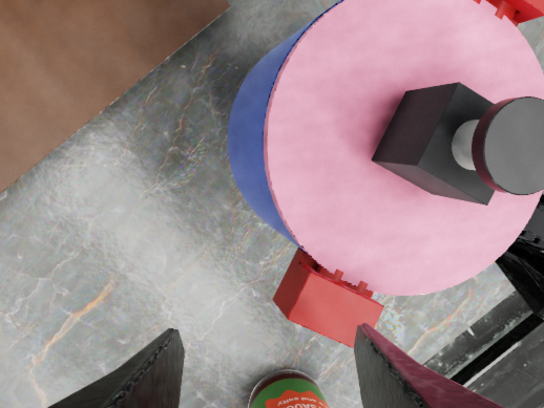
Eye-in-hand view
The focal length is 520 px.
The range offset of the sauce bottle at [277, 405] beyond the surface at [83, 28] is 4 centimetres.
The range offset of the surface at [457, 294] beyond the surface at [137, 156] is 6 centimetres.
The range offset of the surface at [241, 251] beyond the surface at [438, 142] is 17 centimetres.
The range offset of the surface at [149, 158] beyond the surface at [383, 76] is 13 centimetres.
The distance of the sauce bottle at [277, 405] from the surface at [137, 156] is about 17 centimetres.
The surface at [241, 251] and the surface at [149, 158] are 8 centimetres apart.
